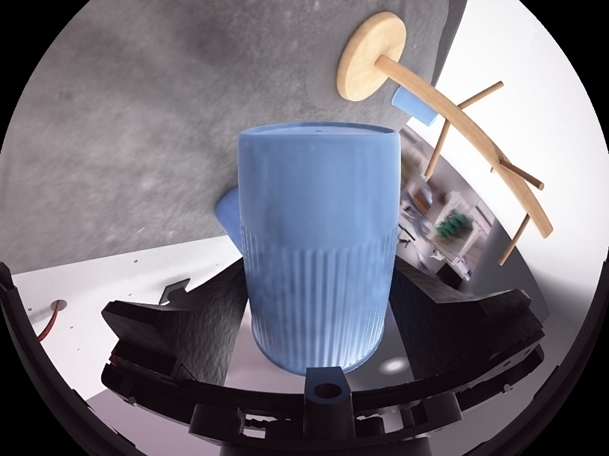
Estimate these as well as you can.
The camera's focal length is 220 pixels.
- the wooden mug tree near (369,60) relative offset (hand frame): 8 centimeters right, then 18 centimeters up, then 19 centimeters forward.
